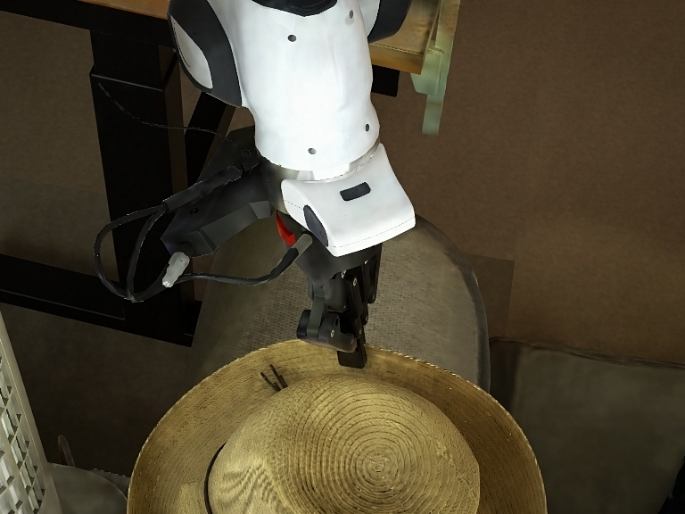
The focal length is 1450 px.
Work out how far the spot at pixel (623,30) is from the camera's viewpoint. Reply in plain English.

The spot at pixel (623,30) sits about 8.1 ft away.

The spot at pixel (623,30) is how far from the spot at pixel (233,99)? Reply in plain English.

5.2 ft

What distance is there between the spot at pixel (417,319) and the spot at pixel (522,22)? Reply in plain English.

My estimate is 4.0 ft.

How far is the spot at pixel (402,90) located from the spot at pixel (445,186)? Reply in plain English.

roughly 0.7 ft

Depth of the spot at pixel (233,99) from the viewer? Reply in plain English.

The depth is 3.3 ft.

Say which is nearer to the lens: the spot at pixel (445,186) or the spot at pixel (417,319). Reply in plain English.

The spot at pixel (417,319) is closer.

